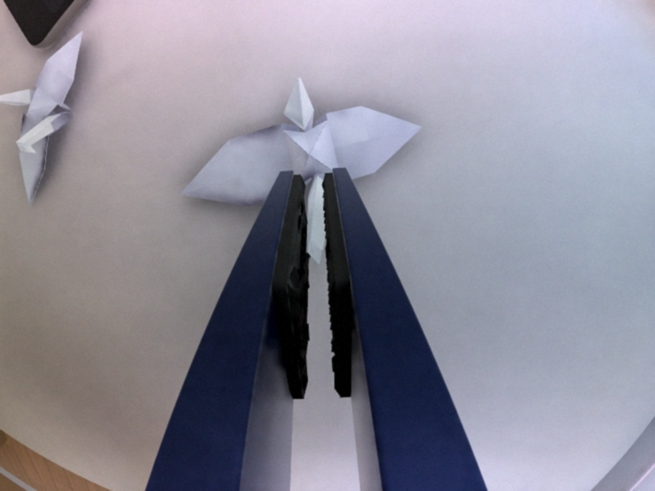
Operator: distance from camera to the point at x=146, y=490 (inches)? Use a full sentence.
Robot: The camera sees the point at x=146, y=490 at a depth of 0.7 in.
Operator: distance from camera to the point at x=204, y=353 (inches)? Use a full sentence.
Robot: The camera sees the point at x=204, y=353 at a depth of 1.2 in.
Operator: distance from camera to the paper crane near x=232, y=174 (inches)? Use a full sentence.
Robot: The camera sees the paper crane near x=232, y=174 at a depth of 4.1 in.
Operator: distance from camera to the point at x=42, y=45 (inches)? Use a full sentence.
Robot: The camera sees the point at x=42, y=45 at a depth of 3.6 in.
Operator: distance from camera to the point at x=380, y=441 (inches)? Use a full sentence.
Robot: The camera sees the point at x=380, y=441 at a depth of 0.9 in.
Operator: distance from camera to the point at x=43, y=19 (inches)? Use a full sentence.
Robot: The camera sees the point at x=43, y=19 at a depth of 3.4 in.
